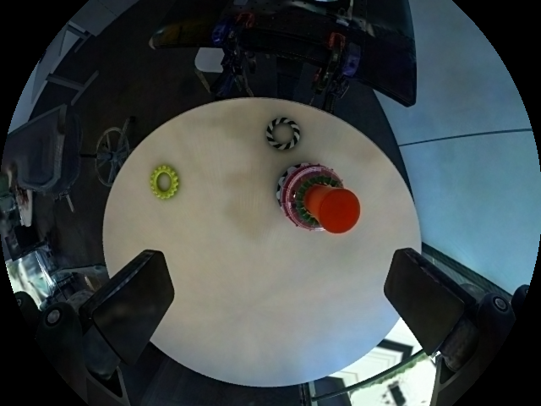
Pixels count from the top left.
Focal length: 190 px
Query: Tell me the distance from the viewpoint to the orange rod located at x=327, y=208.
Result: The orange rod located at x=327, y=208 lies at roughly 15.4 cm from the camera.
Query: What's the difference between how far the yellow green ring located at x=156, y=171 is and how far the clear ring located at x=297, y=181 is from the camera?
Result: The front-to-back separation from the clear ring located at x=297, y=181 back to the yellow green ring located at x=156, y=171 is 11.1 cm.
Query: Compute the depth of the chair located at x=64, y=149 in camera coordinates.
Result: From the lens, the chair located at x=64, y=149 is about 63.8 cm away.
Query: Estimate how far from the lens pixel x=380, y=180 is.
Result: From the viewpoint of this photo, pixel x=380, y=180 is 33.6 cm away.
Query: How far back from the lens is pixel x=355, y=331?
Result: Pixel x=355, y=331 sits 40.5 cm from the camera.
